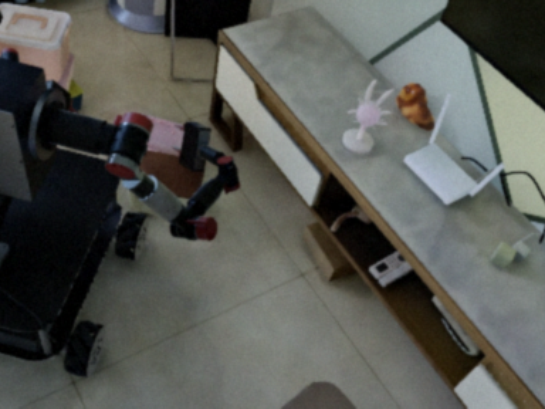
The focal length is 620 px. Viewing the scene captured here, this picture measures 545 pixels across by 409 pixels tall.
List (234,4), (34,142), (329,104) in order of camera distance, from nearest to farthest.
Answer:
(34,142) → (329,104) → (234,4)

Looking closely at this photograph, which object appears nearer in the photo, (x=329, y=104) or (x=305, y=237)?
(x=329, y=104)

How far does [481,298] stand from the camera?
161.0 centimetres

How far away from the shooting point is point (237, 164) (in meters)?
2.347

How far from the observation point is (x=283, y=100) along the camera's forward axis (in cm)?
195.7

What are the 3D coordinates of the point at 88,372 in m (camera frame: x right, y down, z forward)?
(-0.503, 0.460, 1.680)

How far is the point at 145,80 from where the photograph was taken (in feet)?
8.368

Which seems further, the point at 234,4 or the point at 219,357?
the point at 234,4

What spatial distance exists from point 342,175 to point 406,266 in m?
0.357

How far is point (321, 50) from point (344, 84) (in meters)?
0.178

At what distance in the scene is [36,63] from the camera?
2.159 m

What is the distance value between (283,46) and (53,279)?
1.093m

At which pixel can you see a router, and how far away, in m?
[454, 178], 1.821 m

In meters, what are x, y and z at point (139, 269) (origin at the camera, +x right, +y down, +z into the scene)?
(-0.429, 0.209, 1.995)

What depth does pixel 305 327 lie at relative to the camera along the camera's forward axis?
1.968 meters

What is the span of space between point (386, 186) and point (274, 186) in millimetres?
601

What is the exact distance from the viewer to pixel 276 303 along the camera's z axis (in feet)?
6.572

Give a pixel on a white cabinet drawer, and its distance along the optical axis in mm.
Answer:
[253,112], 2115 mm

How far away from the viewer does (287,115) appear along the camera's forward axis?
194.3cm
